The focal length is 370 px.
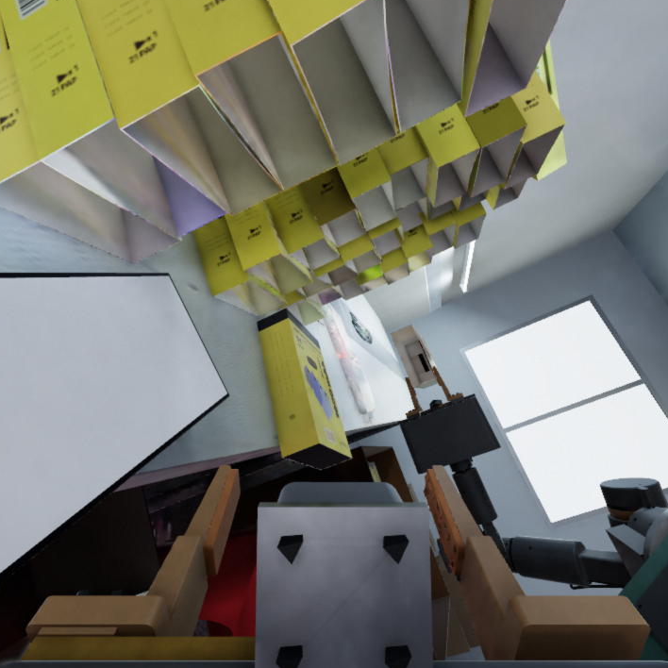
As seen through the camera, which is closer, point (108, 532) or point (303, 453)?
point (303, 453)

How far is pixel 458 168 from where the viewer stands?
0.45 m

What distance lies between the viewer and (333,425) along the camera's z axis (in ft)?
1.50

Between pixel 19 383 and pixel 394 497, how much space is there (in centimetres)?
14.3

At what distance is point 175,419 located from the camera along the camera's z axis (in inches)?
7.98

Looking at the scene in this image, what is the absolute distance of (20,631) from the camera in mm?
693

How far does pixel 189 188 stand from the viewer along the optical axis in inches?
11.15

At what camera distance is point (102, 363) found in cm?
17.1

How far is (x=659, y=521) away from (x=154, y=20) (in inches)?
27.43

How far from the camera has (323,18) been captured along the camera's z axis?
154 millimetres

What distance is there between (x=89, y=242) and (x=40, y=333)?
0.13 m

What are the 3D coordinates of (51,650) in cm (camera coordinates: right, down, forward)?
(-5.7, 6.4, 7.4)

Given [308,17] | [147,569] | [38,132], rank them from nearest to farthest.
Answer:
[308,17] < [38,132] < [147,569]

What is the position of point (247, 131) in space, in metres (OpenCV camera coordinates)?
(-0.055, -0.129, 0.228)

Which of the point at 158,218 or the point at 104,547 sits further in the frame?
the point at 104,547

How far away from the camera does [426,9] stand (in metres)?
0.23

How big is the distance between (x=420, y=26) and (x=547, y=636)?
0.33 metres
